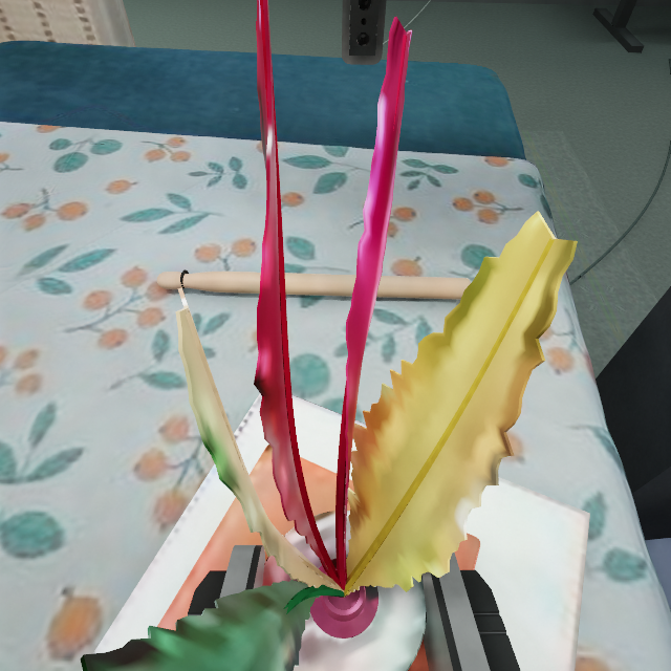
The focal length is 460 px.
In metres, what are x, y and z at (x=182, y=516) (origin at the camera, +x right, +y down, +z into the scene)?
(-0.067, 0.080, 0.205)

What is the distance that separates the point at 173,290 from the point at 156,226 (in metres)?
0.08

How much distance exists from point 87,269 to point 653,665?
42.8 cm

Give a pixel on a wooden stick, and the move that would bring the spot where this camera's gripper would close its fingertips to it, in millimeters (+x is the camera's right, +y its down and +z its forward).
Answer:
(247, 278), offset (-66, -103, 233)

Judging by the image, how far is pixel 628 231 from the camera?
157.4 cm

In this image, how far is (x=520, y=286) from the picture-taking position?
0.140 feet

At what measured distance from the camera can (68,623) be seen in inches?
8.63

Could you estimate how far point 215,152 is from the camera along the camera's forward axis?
0.48m

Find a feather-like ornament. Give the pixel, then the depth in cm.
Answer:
[459, 444], 5.3 cm

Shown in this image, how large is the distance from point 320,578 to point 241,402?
8.64 inches

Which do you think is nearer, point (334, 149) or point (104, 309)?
point (104, 309)

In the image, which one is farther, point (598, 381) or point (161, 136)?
point (598, 381)

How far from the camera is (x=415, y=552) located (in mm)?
66

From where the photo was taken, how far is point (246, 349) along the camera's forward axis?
1.055 feet

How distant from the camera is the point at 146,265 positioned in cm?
37.3

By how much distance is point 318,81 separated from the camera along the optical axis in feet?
1.94

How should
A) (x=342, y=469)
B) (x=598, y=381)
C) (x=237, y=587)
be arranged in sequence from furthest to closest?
(x=598, y=381), (x=237, y=587), (x=342, y=469)

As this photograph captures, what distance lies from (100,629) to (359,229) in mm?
325

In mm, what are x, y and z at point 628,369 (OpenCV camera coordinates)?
(310, 36, 490)
